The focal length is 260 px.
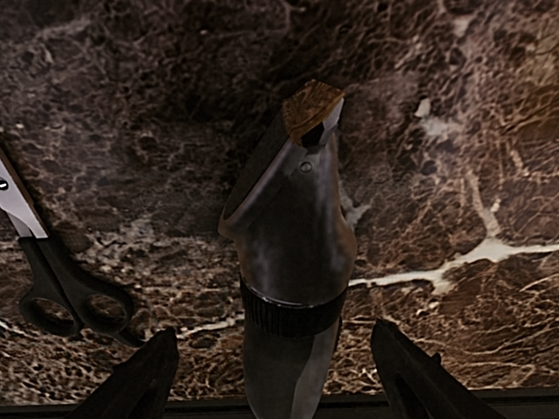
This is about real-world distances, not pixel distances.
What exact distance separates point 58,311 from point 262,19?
0.167 metres

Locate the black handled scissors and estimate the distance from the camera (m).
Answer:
(53, 263), 0.114 m

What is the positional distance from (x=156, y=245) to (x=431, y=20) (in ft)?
0.431

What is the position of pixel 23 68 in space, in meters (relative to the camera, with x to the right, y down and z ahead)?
(-0.084, -0.046, 0.085)

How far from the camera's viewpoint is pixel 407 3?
7.9 centimetres

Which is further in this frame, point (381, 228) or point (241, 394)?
point (241, 394)

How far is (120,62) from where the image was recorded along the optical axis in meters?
0.085

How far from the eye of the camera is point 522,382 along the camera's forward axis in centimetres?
16.9

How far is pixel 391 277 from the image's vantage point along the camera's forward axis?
128 millimetres

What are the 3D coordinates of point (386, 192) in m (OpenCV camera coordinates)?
(0.043, -0.007, 0.107)

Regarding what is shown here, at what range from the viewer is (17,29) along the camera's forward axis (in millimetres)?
80

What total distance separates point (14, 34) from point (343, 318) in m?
0.173

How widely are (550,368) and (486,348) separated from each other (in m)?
0.050

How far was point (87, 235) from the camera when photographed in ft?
0.378

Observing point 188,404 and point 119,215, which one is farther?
point 188,404

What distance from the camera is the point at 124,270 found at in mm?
124

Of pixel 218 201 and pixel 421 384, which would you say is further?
pixel 218 201

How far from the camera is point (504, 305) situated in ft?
0.448
